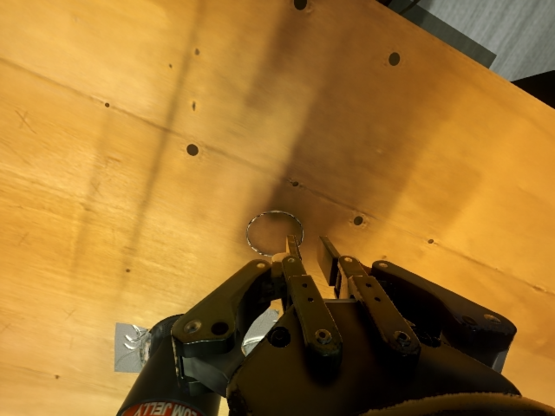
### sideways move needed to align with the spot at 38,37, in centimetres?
19.0 centimetres left.

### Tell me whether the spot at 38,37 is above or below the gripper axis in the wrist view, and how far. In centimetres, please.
15.3 centimetres up.

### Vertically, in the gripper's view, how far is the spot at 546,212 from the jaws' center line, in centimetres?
1.9 centimetres up.

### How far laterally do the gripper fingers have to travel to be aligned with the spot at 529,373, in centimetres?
29.8 centimetres right.

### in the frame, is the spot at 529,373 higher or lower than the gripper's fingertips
Lower.

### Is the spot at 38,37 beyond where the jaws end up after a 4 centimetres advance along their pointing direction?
No.

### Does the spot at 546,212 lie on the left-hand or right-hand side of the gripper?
Right.

